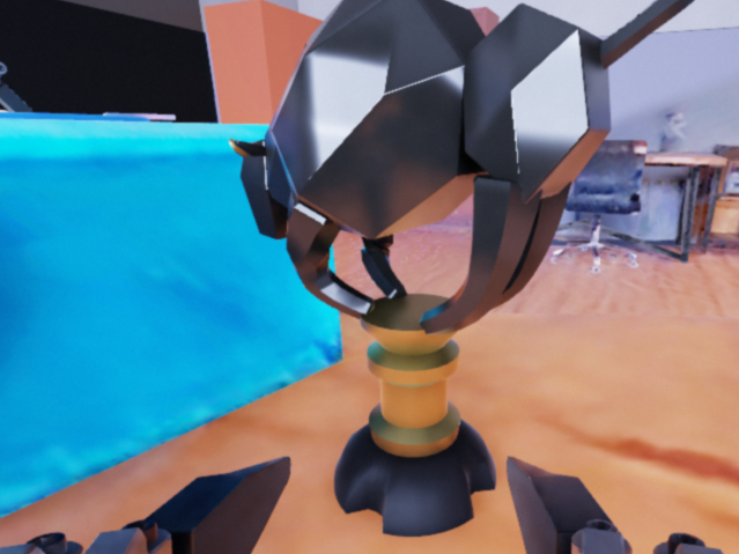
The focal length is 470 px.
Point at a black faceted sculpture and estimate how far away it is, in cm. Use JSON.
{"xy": [372, 102], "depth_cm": 14.0}
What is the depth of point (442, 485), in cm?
19.5
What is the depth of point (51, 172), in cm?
19.5
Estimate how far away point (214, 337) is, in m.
0.264
